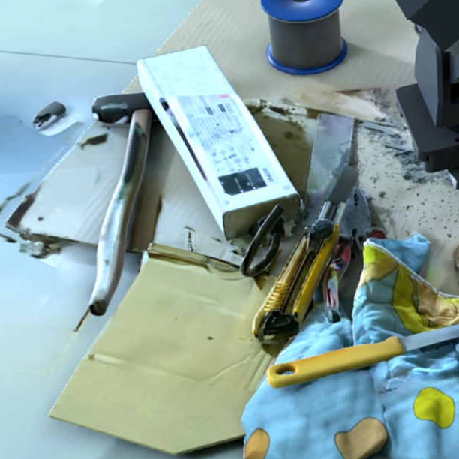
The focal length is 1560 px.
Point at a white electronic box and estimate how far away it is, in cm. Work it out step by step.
Position in the image: (218, 126)
Edge pixels: (185, 164), (257, 124)
Size in pixels = √((257 − 185)² + (164 − 124)²) = 82 px
Actual size ≈ 6.8 cm
Distance = focal length × actual size ÷ size in pixels = 1560 × 6.8 ÷ 82 = 129.4 cm
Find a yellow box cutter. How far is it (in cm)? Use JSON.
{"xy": [295, 283], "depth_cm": 117.8}
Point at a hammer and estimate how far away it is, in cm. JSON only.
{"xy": [116, 109], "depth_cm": 136.7}
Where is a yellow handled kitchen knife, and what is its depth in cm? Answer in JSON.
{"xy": [388, 346], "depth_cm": 110.5}
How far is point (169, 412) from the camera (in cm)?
110.0
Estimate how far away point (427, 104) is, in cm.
116.5
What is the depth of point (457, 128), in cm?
117.7
